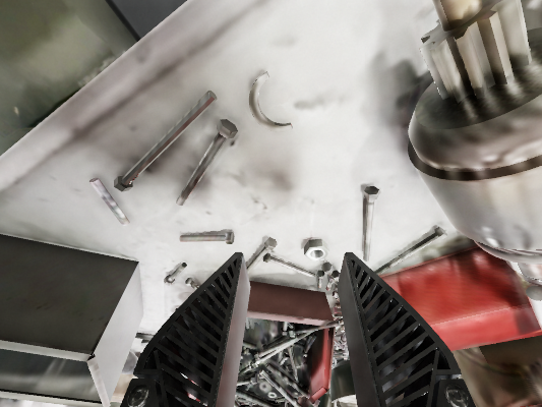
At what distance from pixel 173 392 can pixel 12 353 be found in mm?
233

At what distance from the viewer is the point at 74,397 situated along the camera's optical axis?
7.71 inches

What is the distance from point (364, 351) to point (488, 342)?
167mm

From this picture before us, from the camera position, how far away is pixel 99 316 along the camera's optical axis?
0.157 metres

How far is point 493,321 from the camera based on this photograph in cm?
13.8

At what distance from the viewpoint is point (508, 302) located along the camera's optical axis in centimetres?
13.1

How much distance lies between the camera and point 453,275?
0.518ft

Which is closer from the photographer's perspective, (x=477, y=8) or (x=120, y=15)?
(x=477, y=8)

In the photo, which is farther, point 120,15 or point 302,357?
point 120,15

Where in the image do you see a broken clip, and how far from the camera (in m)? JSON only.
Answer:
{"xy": [255, 88], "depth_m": 0.101}

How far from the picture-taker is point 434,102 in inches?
3.13

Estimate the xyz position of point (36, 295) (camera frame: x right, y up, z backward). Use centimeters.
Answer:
(-14.0, -5.6, -15.6)

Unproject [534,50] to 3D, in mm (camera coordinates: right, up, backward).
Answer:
(75, 44, -61)

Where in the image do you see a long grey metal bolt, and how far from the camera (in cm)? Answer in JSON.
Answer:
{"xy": [152, 154], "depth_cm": 12.3}

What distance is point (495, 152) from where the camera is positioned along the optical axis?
6.2 centimetres

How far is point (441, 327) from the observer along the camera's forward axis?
14.6 cm

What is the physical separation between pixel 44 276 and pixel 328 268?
7.44 inches

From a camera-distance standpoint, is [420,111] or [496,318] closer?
[420,111]
